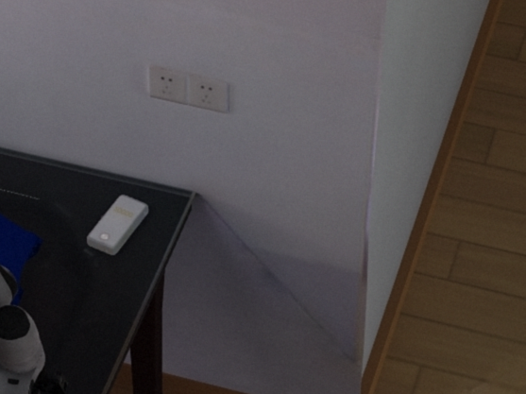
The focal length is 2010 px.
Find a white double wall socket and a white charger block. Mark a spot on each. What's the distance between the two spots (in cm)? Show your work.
White double wall socket: pixel (178, 86), depth ≈ 424.4 cm
White charger block: pixel (127, 217), depth ≈ 437.5 cm
Offset across the image ≈ 30.2 cm
Depth offset = 437.5 − 424.4 = 13.1 cm
Total distance = √(offset across the image² + depth offset²) = √(30.2² + 13.1²) = 32.9 cm
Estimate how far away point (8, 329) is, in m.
3.698
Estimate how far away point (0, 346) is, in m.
3.715
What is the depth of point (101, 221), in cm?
436.7
